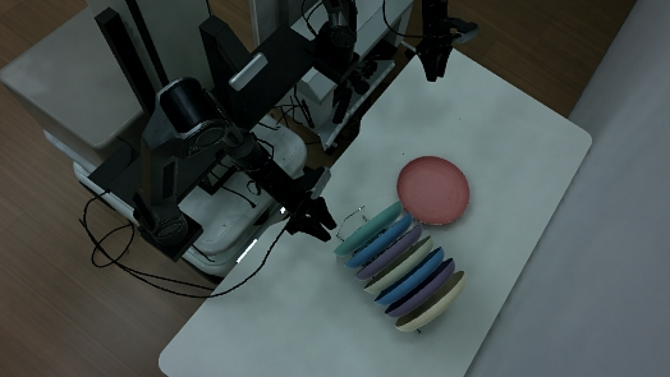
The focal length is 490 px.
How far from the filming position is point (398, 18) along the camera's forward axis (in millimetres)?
2137

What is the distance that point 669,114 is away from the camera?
0.929m

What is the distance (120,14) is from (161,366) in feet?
2.389

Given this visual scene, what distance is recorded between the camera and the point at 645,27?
6.059ft

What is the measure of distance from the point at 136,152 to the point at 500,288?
981mm

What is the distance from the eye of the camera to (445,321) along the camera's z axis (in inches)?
46.12

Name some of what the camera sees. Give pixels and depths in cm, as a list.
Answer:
- green plate (367, 230): 105.5 cm
- purple plate (402, 243): 103.8 cm
- pink plate (421, 191): 130.8 cm

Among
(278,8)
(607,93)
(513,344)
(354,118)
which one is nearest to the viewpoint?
(513,344)

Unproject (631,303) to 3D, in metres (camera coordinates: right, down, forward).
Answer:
(0.388, 0.151, 0.608)

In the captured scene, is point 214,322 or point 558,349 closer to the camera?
point 558,349

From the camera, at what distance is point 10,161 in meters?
2.089

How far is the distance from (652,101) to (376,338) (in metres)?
0.859

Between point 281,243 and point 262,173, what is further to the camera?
point 281,243

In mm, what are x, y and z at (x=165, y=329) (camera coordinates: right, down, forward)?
(-614, 516, 1853)

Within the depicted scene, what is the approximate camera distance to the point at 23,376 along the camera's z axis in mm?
1768

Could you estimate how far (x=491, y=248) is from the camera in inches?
49.42

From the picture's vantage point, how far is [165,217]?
3.014 feet

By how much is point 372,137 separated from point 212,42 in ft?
1.815
